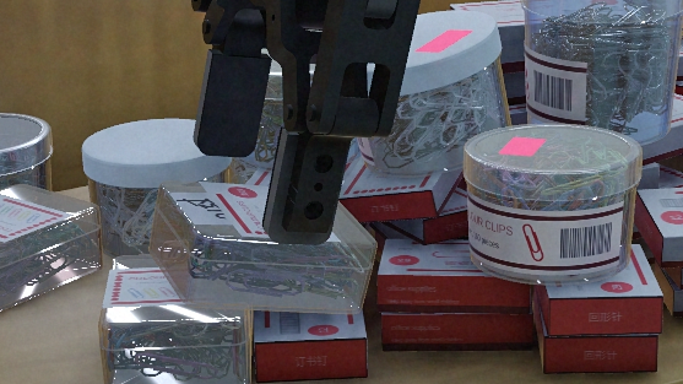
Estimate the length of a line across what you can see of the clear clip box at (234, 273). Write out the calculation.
Physical size ≈ 7.7 cm
Edge pixels: (148, 250), (361, 309)
Size in the image = √((361 − 148)² + (309 − 250)²) = 221 px
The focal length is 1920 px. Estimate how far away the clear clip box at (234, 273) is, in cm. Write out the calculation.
Distance from the camera = focal length × physical size ÷ size in the image = 1920 × 7.7 ÷ 221 = 66.9 cm
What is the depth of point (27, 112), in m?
0.849
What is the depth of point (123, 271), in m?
0.690
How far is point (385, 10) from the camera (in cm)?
56.9
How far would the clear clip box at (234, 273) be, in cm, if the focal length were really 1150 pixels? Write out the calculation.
Distance from the camera = focal length × physical size ÷ size in the image = 1150 × 7.7 ÷ 221 = 40.1 cm
